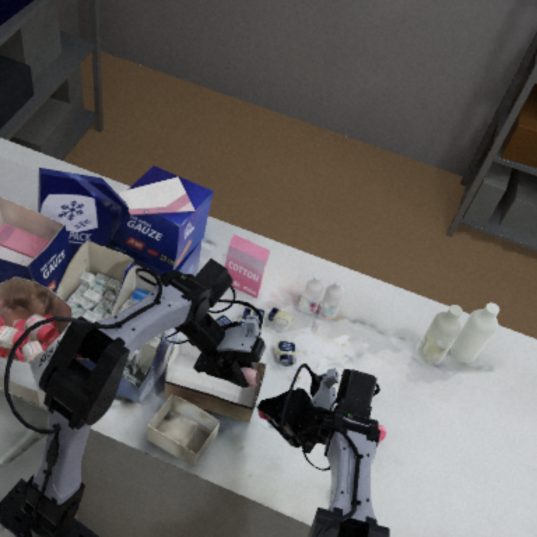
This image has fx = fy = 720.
> would the small beige carton at (196, 431) be more than 0.26 m across
Nope.
